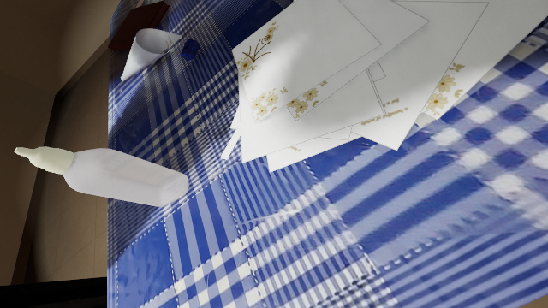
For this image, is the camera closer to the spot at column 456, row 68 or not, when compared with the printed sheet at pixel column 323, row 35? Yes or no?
Yes.

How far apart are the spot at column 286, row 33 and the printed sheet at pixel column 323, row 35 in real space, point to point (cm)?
Roughly 4.4 centimeters.

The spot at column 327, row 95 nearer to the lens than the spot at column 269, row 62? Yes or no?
Yes.

